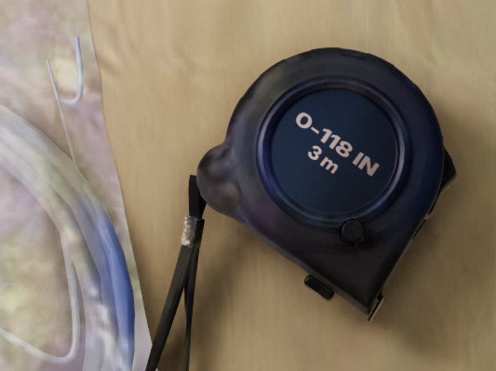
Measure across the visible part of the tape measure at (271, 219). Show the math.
Real size ~ 6.0 cm
Edge pixels: (196, 174), (385, 287)
Size in the image = sqrt((385 - 196)**2 + (287 - 174)**2) = 220 px
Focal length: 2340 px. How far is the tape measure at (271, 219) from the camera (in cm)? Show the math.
Distance = focal length * real size / size in the image = 2340 * 6.0 / 220 = 63.8 cm
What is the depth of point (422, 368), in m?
0.66
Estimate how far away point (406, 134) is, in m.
0.63
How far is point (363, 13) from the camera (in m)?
0.68
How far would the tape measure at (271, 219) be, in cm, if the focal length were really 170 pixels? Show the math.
Distance = focal length * real size / size in the image = 170 * 6.0 / 220 = 4.6 cm
